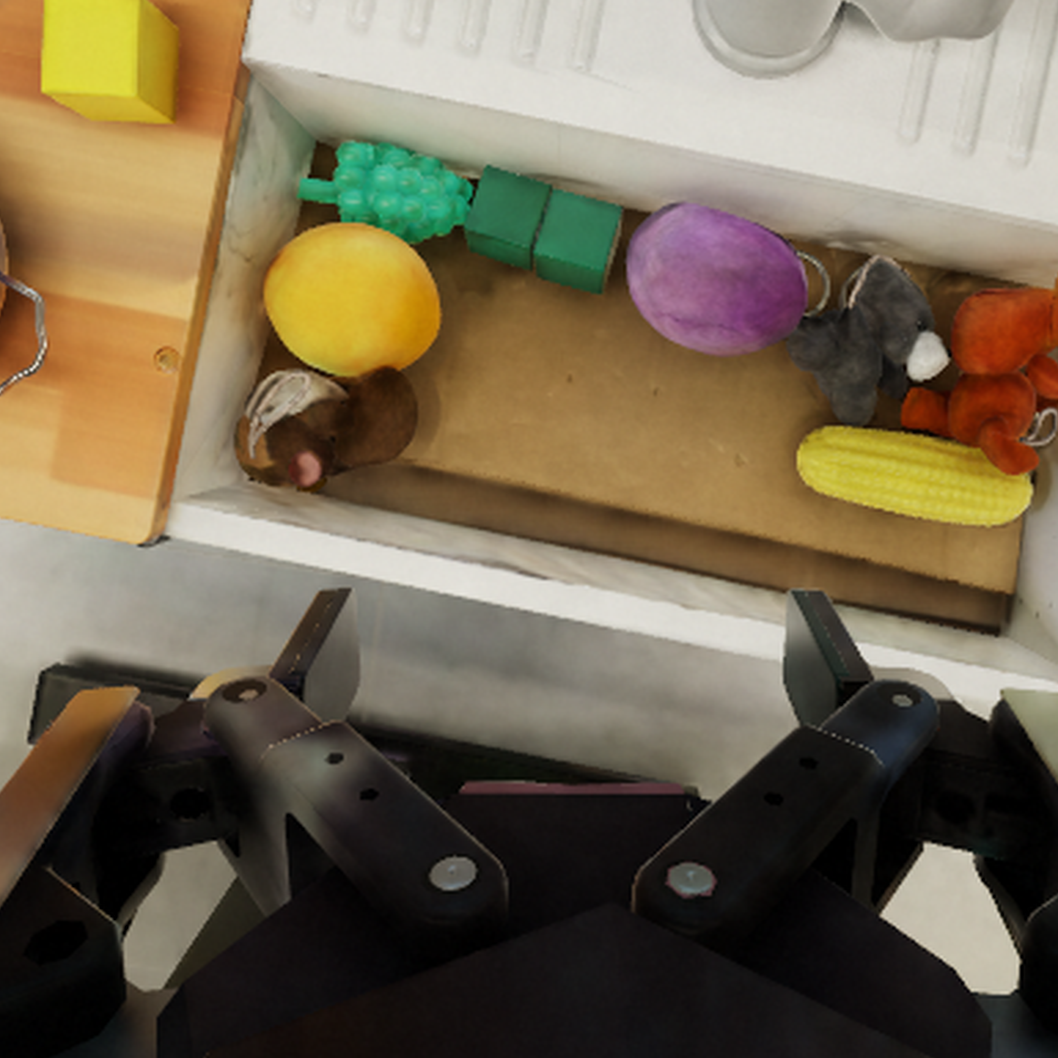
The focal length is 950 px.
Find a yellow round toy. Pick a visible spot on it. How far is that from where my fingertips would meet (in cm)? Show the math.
Where the fingertips would meet: at (570, 612), depth ≈ 20.4 cm
Yellow round toy: at (317, 309), depth ≈ 34.5 cm
Forward = object depth - fingertip depth = 34.5 - 20.4 = 14.1 cm
Right of the fingertips ≈ -9.2 cm
Down from the fingertips ≈ -8.1 cm
Total distance = √(forward² + right² + down²) = √(14.1² + (-9.2)² + (-8.1)²) = 18.7 cm
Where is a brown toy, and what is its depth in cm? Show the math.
Position in the image: (322, 435)
Opposite edges: (233, 433), (417, 428)
Size in pixels = √((417 - 233)² + (433 - 428)²) = 184 px
Physical size ≈ 7.1 cm
Distance = focal length · physical size / size in pixels = 950 · 7.1 / 184 = 36.7 cm
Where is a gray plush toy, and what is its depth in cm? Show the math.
Position in the image: (847, 372)
Opposite edges: (818, 384), (925, 298)
Size in pixels = √((925 - 818)² + (384 - 298)²) = 137 px
Physical size ≈ 5.3 cm
Distance = focal length · physical size / size in pixels = 950 · 5.3 / 137 = 36.8 cm
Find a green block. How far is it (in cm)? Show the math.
Position in the image: (581, 262)
Opposite edges: (565, 285), (589, 198)
Size in pixels = √((589 - 565)² + (285 - 198)²) = 90 px
Physical size ≈ 3.9 cm
Distance = focal length · physical size / size in pixels = 950 · 3.9 / 90 = 41.2 cm
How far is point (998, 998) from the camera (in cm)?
10.2
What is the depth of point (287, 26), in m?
0.31
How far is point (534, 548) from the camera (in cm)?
38.3
